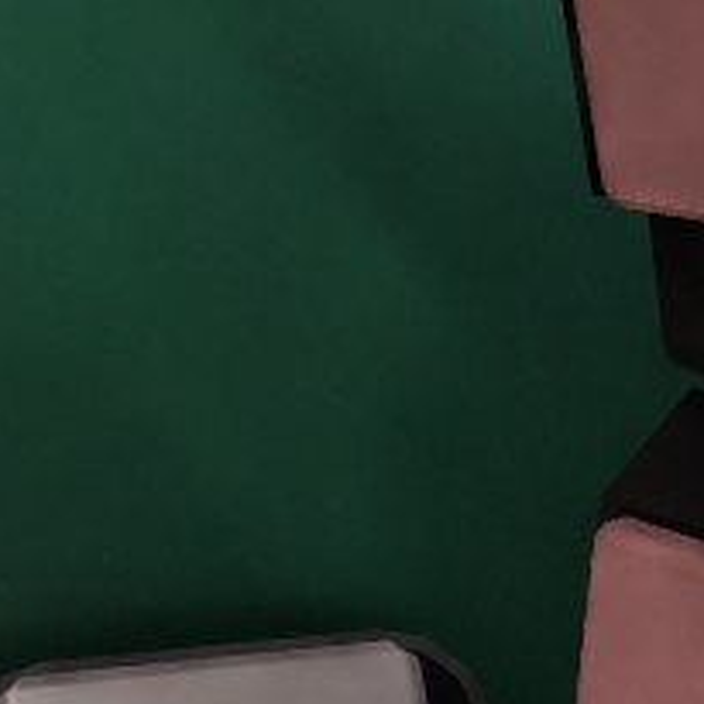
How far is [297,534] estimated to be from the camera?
0.447 ft

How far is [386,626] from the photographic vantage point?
134mm

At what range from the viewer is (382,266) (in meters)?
0.151

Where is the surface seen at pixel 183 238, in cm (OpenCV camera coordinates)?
(-1.5, -1.0, 14.9)

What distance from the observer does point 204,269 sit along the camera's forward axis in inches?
5.80

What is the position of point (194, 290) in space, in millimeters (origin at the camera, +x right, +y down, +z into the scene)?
(-14, -6, 146)

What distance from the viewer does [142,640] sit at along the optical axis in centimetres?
12.9

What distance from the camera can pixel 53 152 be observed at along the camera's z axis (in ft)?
0.495

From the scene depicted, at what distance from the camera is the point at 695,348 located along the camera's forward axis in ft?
0.321

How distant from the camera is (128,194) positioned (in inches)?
5.91

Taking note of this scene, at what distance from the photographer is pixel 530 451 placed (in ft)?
0.473

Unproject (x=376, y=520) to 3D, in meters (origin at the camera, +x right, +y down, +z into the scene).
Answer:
(0.002, 0.014, 0.138)
